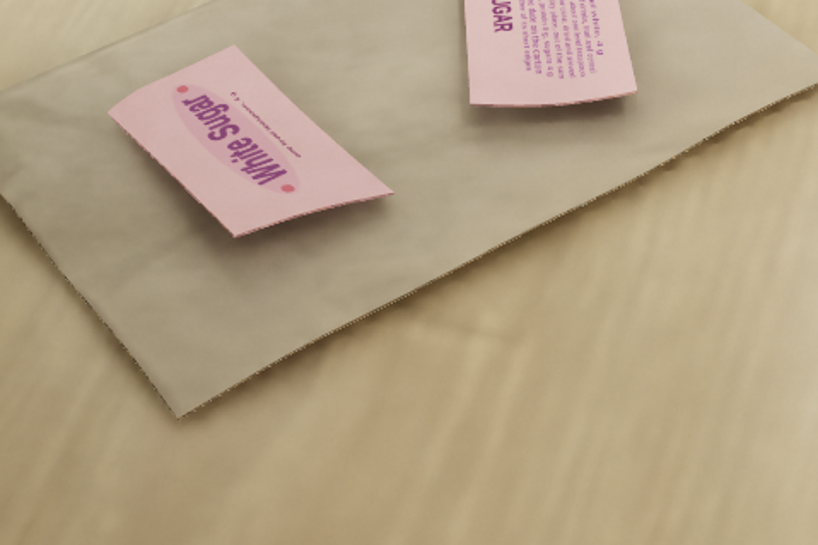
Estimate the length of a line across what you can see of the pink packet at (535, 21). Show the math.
Actual span ≈ 3.4 cm
Edges: (466, 26), (621, 17)
Apparent span = sqrt((621 - 466)^2 + (26 - 17)^2) = 155 px
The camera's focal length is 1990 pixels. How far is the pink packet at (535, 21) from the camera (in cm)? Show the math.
Distance from the camera = focal length * actual span / apparent span = 1990 * 3.4 / 155 = 43.7 cm
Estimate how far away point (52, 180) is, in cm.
42.0
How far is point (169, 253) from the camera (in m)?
0.404
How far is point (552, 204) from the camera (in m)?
0.401
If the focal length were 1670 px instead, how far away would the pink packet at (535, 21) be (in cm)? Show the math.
Distance from the camera = focal length * actual span / apparent span = 1670 * 3.4 / 155 = 36.6 cm
